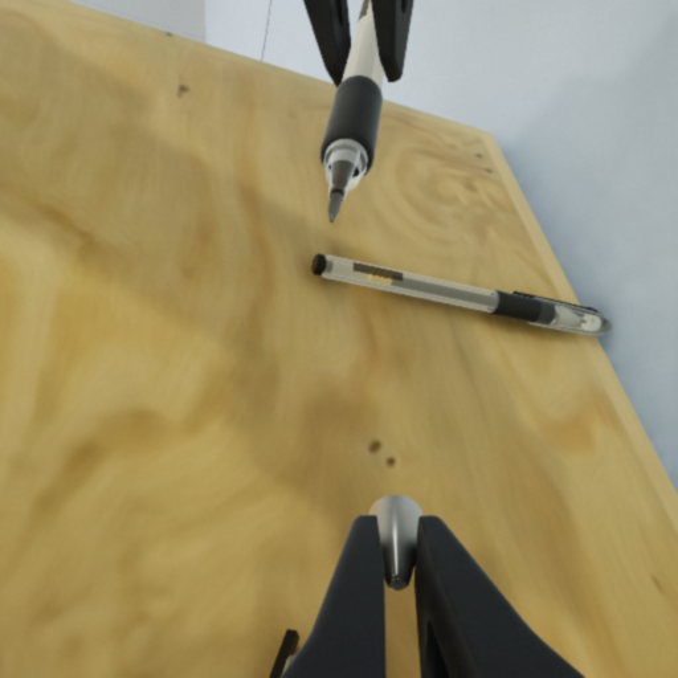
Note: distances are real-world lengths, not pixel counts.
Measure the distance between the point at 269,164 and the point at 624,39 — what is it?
191 millimetres

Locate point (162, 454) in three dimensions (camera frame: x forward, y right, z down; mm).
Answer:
(203, -52, 34)

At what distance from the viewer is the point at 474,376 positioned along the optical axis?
281 mm

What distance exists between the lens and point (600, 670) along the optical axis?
211 millimetres

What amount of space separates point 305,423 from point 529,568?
0.09 meters

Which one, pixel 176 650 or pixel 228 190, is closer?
pixel 176 650

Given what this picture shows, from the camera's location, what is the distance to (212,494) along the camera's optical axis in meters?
0.20

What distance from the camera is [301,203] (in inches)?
12.45

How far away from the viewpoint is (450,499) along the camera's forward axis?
23.3 centimetres

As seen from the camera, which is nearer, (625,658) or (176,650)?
(176,650)

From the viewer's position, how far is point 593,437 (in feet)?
0.93

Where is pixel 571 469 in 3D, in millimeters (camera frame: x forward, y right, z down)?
(266, 89, 50)

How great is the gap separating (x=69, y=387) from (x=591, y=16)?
13.20 inches

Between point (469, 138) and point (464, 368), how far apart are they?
0.21 meters

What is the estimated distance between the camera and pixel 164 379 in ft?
0.73

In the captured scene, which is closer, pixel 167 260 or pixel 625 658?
pixel 625 658

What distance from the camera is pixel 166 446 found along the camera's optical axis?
0.21 m

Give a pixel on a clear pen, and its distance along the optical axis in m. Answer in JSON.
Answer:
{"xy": [415, 286], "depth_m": 0.292}
